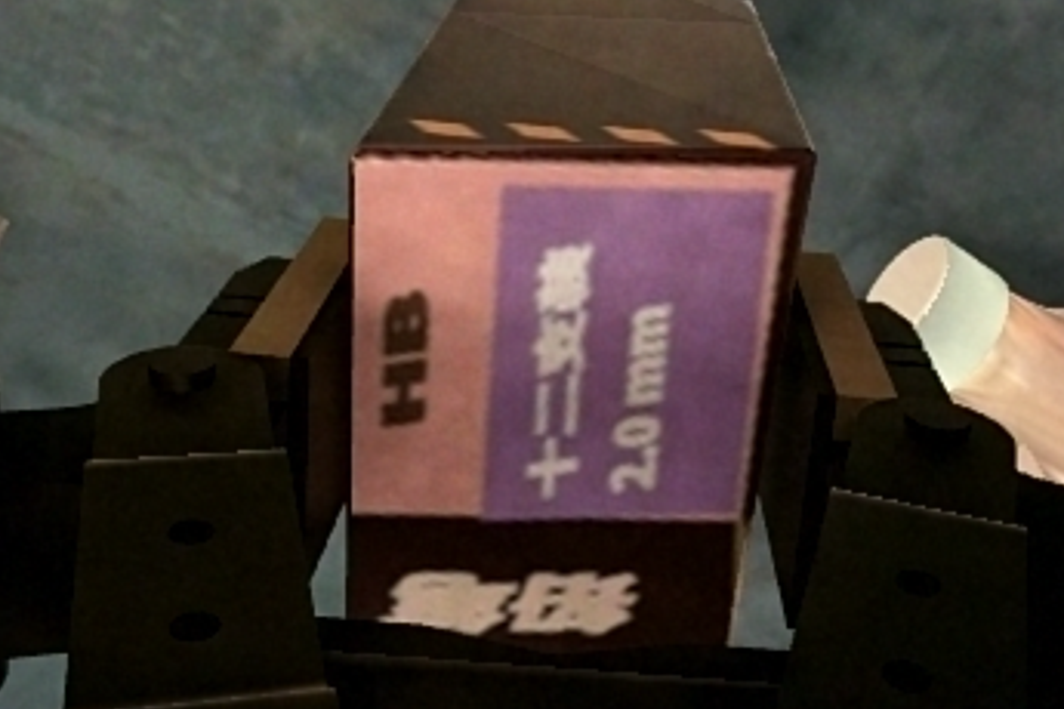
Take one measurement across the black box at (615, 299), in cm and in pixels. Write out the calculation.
Actual size ≈ 3.9 cm
Edge pixels: (349, 253), (785, 329)
Apparent size = √((785 − 349)² + (329 − 253)²) = 443 px
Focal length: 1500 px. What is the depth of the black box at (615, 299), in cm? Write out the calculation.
Distance from the camera = focal length × actual size / apparent size = 1500 × 3.9 / 443 = 13.2 cm
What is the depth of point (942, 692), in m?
0.076
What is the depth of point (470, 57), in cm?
16.0
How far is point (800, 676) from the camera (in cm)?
7.6
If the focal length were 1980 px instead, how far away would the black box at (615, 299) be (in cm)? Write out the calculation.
Distance from the camera = focal length × actual size / apparent size = 1980 × 3.9 / 443 = 17.4 cm
